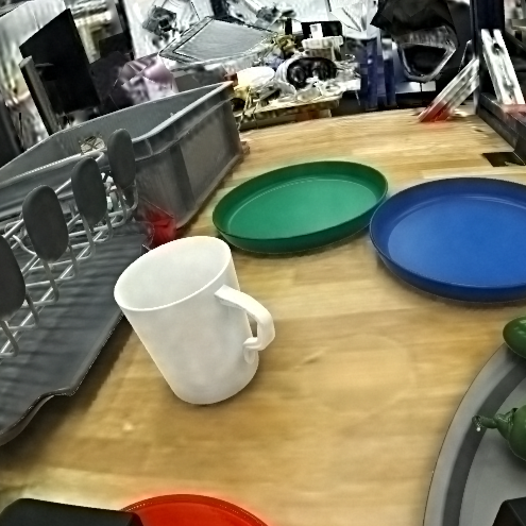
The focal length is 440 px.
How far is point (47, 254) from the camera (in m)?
0.278
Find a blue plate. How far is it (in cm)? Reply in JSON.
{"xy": [475, 250], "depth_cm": 34.4}
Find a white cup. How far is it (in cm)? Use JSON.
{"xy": [172, 319], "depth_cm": 22.0}
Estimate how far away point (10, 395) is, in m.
0.275
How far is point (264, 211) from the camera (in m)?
0.466
